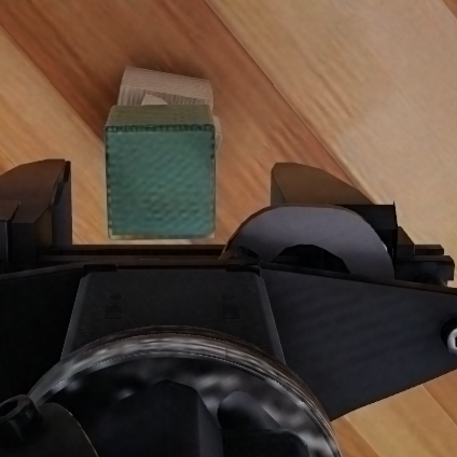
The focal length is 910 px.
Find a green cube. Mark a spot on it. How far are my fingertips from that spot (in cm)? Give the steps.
Where the fingertips would meet: at (170, 203), depth: about 20.5 cm
Green cube: at (182, 163), depth: about 22.9 cm
Ahead = object depth - fingertip depth = 22.9 - 20.5 = 2.4 cm
Right of the fingertips: about 0.3 cm
Down from the fingertips: about -0.9 cm
Straight-line distance = sqrt(ahead^2 + right^2 + down^2) = sqrt(2.4^2 + 0.3^2 + (-0.9)^2) = 2.6 cm
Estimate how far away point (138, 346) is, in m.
0.095
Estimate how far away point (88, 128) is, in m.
0.315
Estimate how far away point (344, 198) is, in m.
0.173
